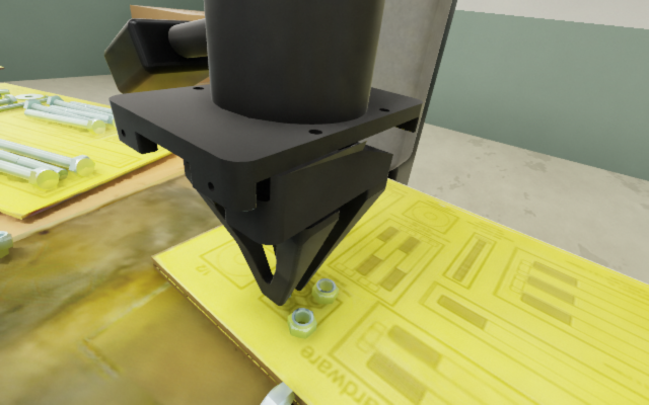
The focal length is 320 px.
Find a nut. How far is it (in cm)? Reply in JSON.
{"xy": [328, 299], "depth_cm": 17.4}
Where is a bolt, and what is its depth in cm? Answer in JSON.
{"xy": [100, 126], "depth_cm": 34.3}
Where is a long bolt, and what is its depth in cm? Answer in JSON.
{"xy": [83, 168], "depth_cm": 26.0}
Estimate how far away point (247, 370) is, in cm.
15.1
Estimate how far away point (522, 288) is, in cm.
20.7
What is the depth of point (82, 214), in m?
0.236
